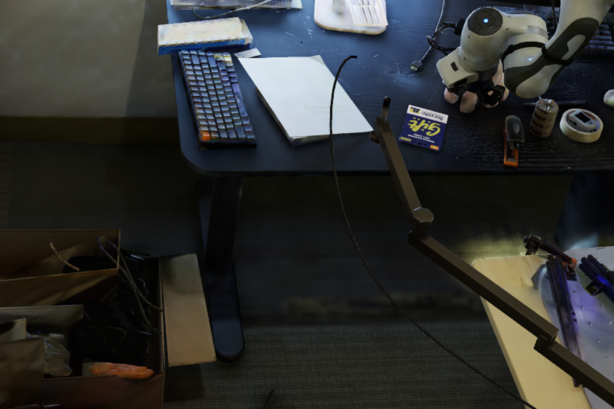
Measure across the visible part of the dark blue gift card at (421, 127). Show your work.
Real size ≈ 9.1 cm
Edges: (404, 122), (443, 133)
Size in pixels = √((443 - 404)² + (133 - 122)²) = 41 px
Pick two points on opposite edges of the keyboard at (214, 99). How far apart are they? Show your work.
Real size ≈ 12.5 cm
Edges: (188, 106), (241, 93)
Size in pixels = √((241 - 188)² + (106 - 93)²) = 55 px
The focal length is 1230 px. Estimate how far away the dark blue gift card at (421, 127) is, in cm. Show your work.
Depth = focal length × real size / size in pixels = 1230 × 9.1 / 41 = 273.0 cm
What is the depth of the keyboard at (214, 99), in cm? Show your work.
Depth = focal length × real size / size in pixels = 1230 × 12.5 / 55 = 279.5 cm
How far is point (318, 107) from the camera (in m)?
2.726
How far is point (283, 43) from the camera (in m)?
2.926
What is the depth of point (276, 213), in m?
3.521
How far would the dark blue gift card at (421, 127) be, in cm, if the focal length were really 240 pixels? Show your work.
Depth = focal length × real size / size in pixels = 240 × 9.1 / 41 = 53.3 cm
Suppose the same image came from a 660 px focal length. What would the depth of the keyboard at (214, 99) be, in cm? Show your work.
Depth = focal length × real size / size in pixels = 660 × 12.5 / 55 = 150.0 cm
